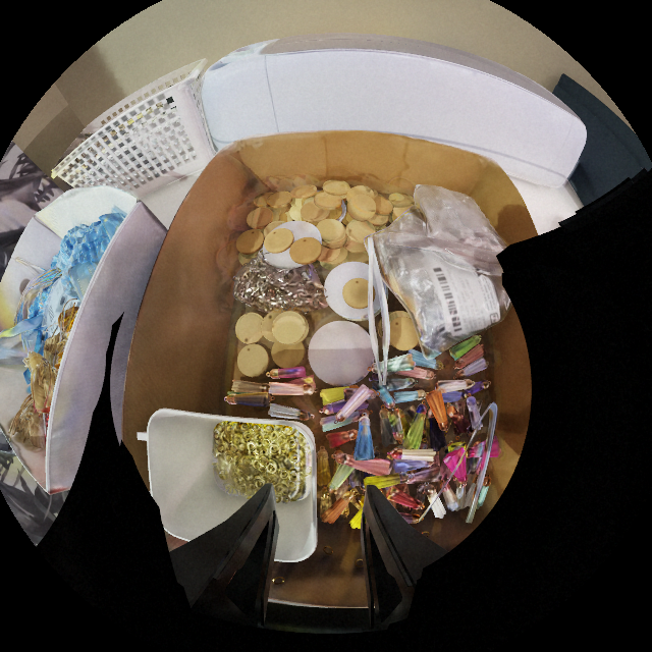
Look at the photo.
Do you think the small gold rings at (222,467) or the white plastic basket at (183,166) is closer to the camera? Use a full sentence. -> Measured from the camera, the closer of the small gold rings at (222,467) and the white plastic basket at (183,166) is the small gold rings.
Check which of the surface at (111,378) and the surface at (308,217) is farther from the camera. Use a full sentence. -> When the surface at (111,378) and the surface at (308,217) are compared by camera distance, the farther is the surface at (308,217).
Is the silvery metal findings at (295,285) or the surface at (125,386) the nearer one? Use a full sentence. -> Comparing the silvery metal findings at (295,285) and the surface at (125,386), the smaller distance from the camera belongs to the surface at (125,386).
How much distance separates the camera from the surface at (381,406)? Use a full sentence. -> The range from the camera to the surface at (381,406) is 17.5 centimetres.
